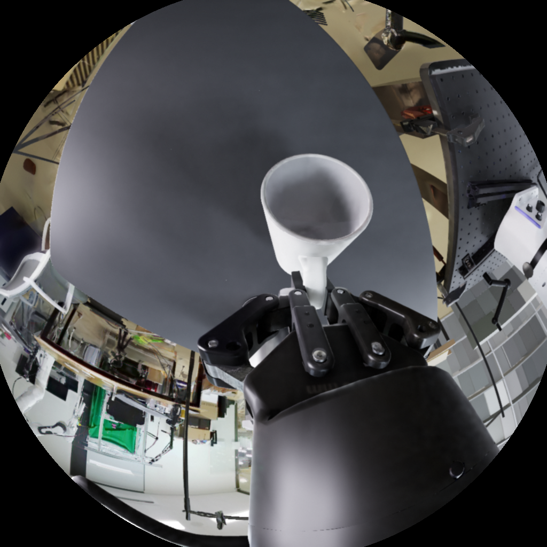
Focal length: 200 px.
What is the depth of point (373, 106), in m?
0.156
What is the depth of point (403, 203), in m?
0.249
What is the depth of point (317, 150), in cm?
20.2
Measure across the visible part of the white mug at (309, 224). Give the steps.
True span ~ 6.9 cm
Edges: (260, 197), (347, 245)
Span in the image = sqrt((347 - 260)**2 + (245 - 197)**2) = 99 px
